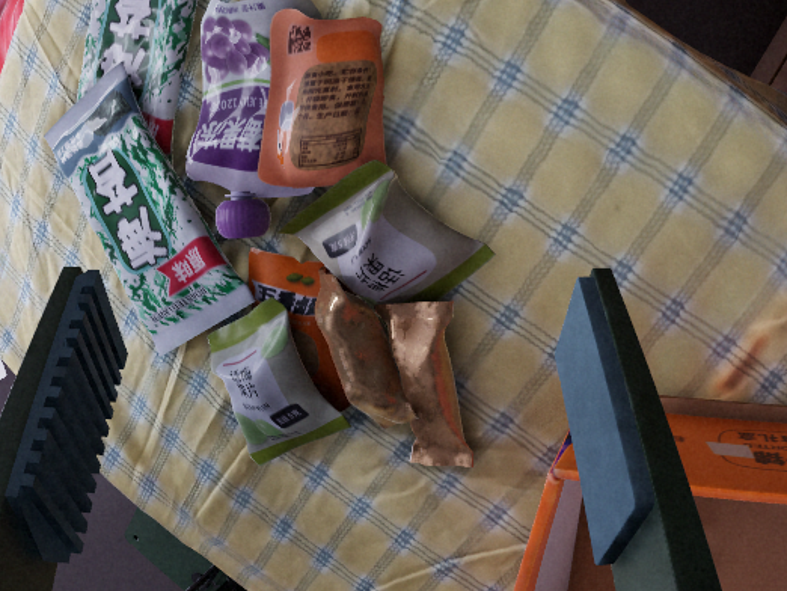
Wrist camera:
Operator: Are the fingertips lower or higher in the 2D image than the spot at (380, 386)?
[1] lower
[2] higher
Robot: 2
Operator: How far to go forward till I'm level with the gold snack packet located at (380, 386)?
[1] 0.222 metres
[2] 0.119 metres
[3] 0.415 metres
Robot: 2
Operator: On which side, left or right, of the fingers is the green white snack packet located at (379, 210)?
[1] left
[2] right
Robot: 2
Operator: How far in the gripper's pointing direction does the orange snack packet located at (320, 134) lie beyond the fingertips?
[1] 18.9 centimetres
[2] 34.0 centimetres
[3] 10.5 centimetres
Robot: 1
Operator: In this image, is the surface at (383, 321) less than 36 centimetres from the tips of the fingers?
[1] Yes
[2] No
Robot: 1
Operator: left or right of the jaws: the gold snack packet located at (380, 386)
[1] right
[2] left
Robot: 1
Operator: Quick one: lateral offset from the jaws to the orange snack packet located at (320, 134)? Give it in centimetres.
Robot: Left by 1.4 centimetres
